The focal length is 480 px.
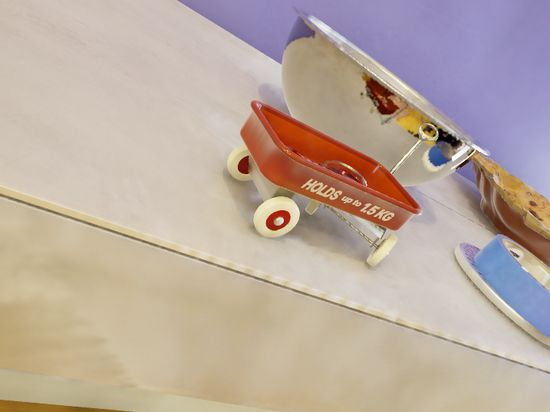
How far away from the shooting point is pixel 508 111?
0.802 m

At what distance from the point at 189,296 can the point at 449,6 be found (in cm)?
61.6

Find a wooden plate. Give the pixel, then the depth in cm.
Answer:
[515, 202], 53.6 cm

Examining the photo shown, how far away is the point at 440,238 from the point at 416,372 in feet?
0.518

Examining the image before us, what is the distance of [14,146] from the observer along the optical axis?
161 mm

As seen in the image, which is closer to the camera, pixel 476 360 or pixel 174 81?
pixel 476 360

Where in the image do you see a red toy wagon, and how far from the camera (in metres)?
(278,182), 0.202 metres

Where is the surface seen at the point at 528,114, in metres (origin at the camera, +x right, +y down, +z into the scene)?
(0.423, -0.153, 0.819)

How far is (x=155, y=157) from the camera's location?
215 millimetres

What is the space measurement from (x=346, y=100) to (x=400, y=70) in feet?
1.328

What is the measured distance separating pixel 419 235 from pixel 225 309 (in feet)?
0.725

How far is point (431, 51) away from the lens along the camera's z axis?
0.690m

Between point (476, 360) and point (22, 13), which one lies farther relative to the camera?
point (476, 360)

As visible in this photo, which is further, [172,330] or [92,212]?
[172,330]

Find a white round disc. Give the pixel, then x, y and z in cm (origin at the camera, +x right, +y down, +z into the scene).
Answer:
(469, 252), at (15.5, 3.7, 39.1)

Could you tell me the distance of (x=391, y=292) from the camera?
0.842ft

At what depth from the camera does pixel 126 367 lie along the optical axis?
210 millimetres

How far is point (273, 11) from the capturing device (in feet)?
1.934

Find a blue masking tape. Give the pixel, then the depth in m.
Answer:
[511, 268], 0.343 m

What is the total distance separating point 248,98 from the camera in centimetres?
39.2

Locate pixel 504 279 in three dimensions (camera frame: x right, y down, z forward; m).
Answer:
(0.161, 0.052, 0.345)
